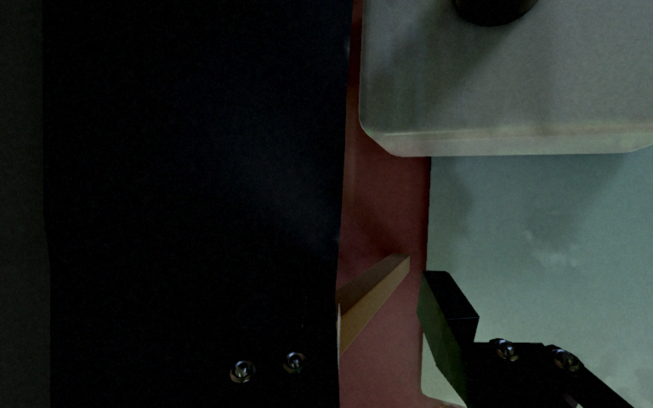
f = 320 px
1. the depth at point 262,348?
8.6 centimetres
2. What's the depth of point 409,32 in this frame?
56.0 centimetres
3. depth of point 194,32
7.5 centimetres
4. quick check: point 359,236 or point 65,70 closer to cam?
point 65,70
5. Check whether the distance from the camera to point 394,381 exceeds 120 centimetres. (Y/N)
N
